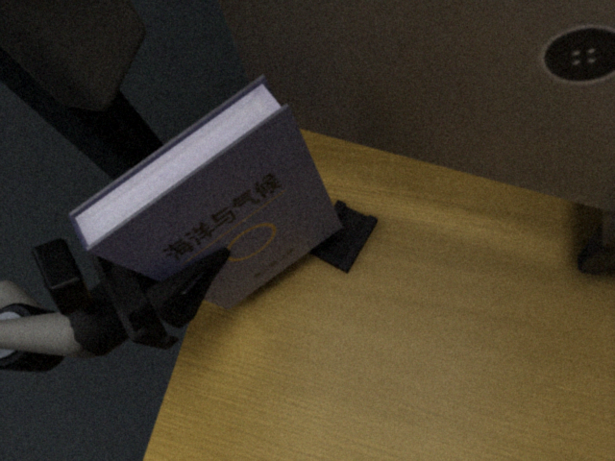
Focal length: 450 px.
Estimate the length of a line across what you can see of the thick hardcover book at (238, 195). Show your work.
Real size ≈ 16.7 cm
Edge pixels: (134, 271), (307, 147)
Apparent size = √((307 − 134)² + (271 − 147)²) = 213 px
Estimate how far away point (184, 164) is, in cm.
31.0
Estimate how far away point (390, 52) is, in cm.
33.2
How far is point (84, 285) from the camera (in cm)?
32.0
